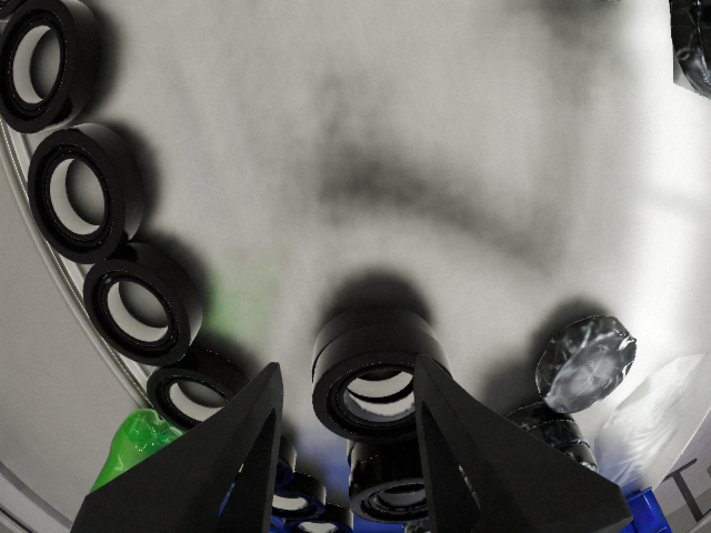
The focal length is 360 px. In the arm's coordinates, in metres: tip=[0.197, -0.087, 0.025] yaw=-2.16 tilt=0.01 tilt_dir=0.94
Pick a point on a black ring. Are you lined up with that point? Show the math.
Black ring: at (124, 264)
Where the gripper would land: (349, 265)
Error right in the picture ≈ -0.113 m
Error up in the picture ≈ 0.011 m
Picture right, in the arm's axes = (cos(yaw), sin(yaw)) = (cos(-2.16), sin(-2.16)) = (-0.556, -0.831)
Picture up, in the arm's axes = (-sin(yaw), cos(yaw)) = (0.831, -0.556)
Move = error right × picture right + error up × picture up = -0.113 × (-0.556, -0.831) + 0.011 × (0.831, -0.556) = (0.072, 0.088) m
Target = tip + move = (0.197, -0.087) + (0.072, 0.088) = (0.269, 0.001) m
Distance to move = √(0.072² + 0.088²) = 0.114 m
Lined up (within 0.02 m)? 0.114 ≥ 0.02, so no
